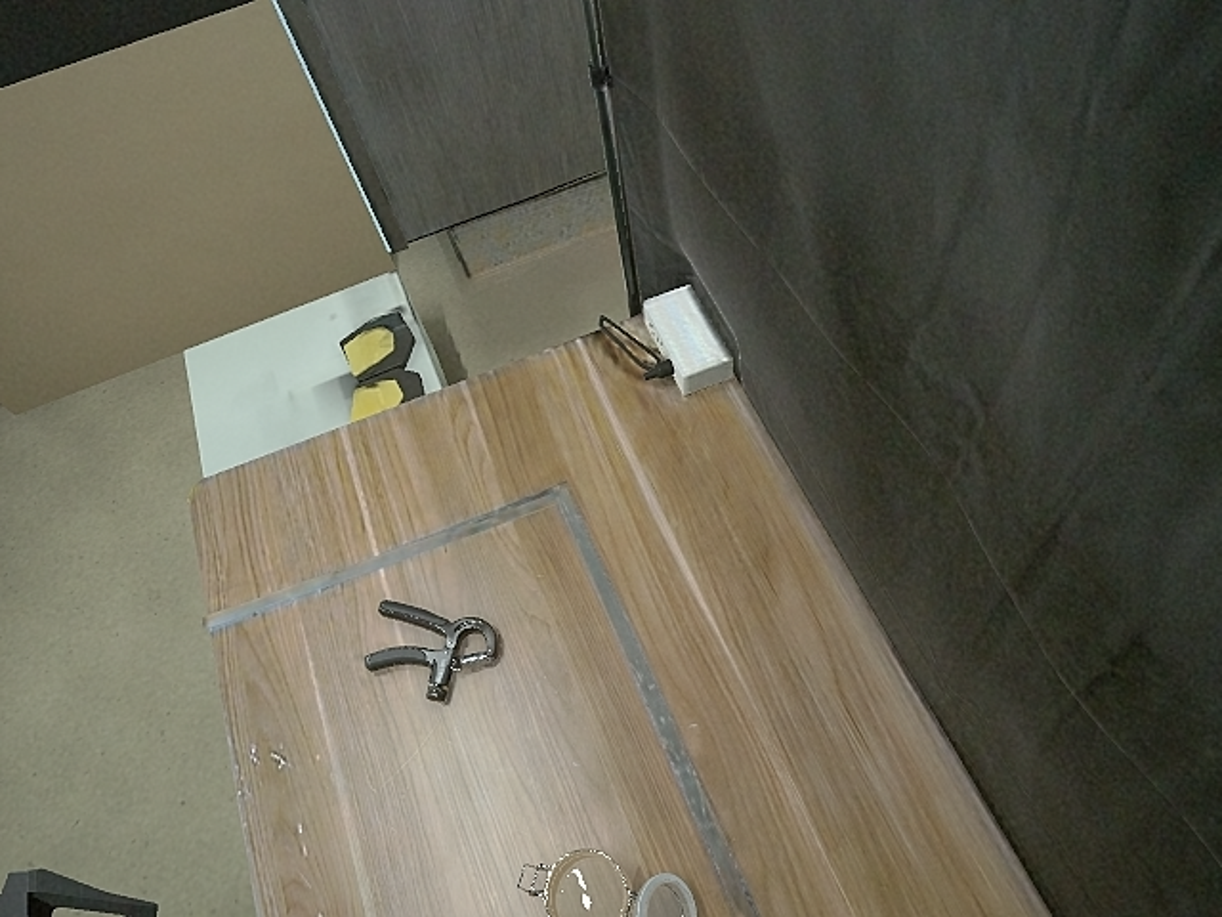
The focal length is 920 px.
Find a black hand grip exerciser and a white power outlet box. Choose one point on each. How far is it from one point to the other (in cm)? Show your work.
Black hand grip exerciser: at (421, 619), depth ≈ 107.7 cm
White power outlet box: at (705, 358), depth ≈ 118.7 cm
Gap in the image plane ≈ 46.8 cm
Depth gap = 118.7 - 107.7 = 11.0 cm
Distance = √(gap in the image plane² + depth gap²) = √(46.8² + 11.0²) = 48.1 cm
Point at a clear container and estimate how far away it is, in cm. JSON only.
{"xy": [583, 868], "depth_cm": 94.2}
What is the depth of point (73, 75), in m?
1.84
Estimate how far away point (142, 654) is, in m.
2.08
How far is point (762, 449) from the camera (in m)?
1.16
